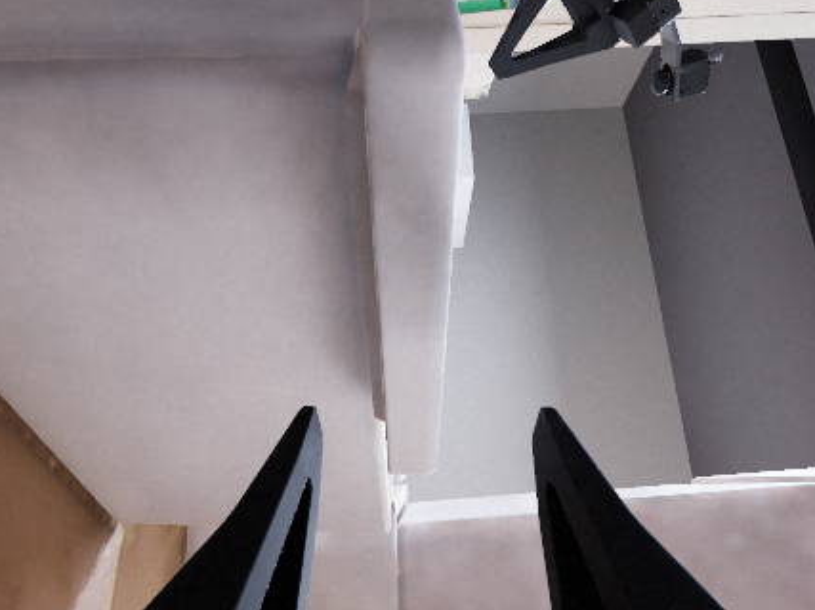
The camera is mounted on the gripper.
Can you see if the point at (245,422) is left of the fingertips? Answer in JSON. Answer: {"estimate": true}
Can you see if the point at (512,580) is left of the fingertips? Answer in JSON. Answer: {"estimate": false}
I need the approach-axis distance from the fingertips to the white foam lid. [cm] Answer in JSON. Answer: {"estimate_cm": 2.0}
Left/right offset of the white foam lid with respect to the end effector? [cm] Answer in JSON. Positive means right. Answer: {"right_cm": -0.8}
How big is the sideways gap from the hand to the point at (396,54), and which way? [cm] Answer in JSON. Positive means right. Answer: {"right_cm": -0.6}
